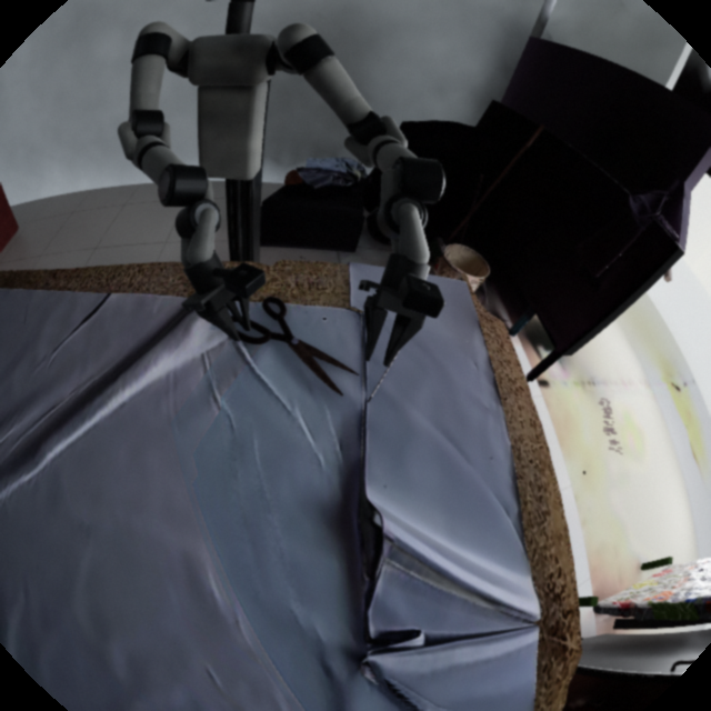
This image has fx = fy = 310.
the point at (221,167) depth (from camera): 27.3 in
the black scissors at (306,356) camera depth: 20.1 in
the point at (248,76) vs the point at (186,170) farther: the point at (248,76)
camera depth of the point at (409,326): 15.4 in
